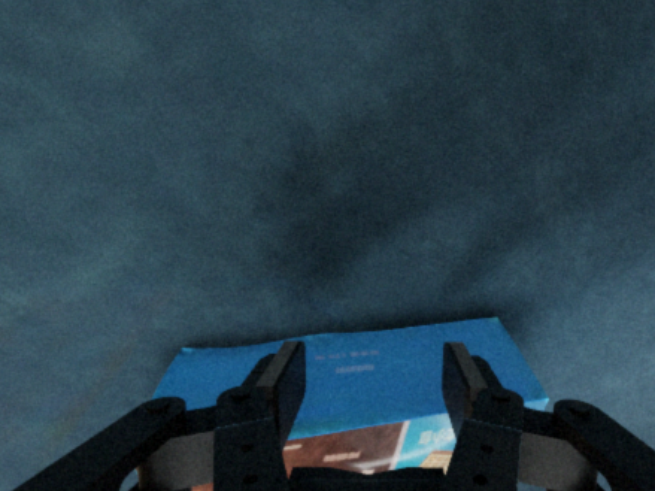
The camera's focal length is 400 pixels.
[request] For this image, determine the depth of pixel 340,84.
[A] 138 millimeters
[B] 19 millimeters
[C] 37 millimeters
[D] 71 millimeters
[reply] A
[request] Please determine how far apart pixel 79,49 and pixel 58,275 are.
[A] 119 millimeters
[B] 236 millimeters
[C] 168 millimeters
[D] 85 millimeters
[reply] D
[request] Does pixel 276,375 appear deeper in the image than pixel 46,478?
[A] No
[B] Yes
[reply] B
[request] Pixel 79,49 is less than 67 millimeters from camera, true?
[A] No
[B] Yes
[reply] A
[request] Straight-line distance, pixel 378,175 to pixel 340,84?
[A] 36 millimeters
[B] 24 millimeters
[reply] A
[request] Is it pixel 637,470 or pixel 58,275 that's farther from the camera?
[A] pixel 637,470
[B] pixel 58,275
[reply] B
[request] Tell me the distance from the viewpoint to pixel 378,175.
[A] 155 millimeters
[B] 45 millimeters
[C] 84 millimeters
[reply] A
